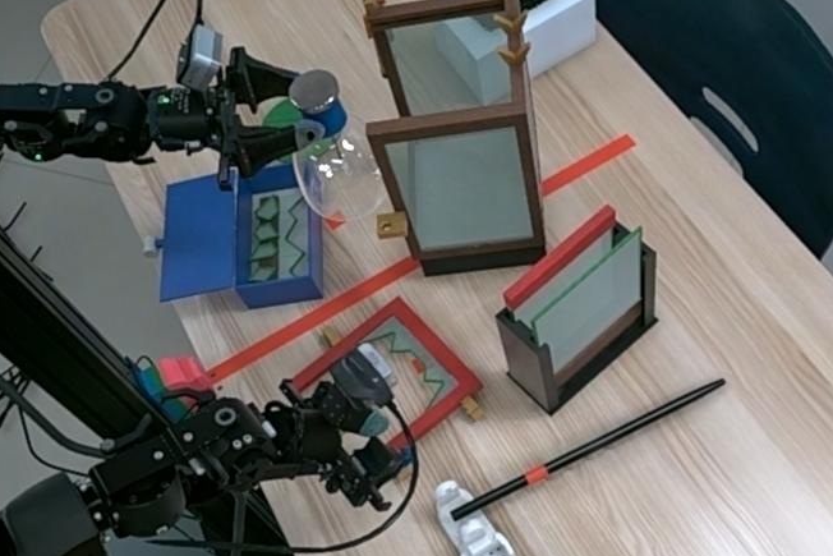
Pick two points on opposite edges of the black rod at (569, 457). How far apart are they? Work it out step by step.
Physical size: about 29.7 cm
Endpoints: (451, 517), (725, 380)
Size in the image = sqrt((725 - 451)^2 + (517 - 380)^2) = 306 px
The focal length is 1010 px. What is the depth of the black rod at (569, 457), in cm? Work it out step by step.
Distance from the camera = focal length * physical size / size in the image = 1010 * 29.7 / 306 = 98.0 cm
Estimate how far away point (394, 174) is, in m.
0.926
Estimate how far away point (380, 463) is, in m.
0.874
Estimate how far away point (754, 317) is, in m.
1.005
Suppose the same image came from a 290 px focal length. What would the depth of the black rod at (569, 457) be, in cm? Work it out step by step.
Distance from the camera = focal length * physical size / size in the image = 290 * 29.7 / 306 = 28.1 cm
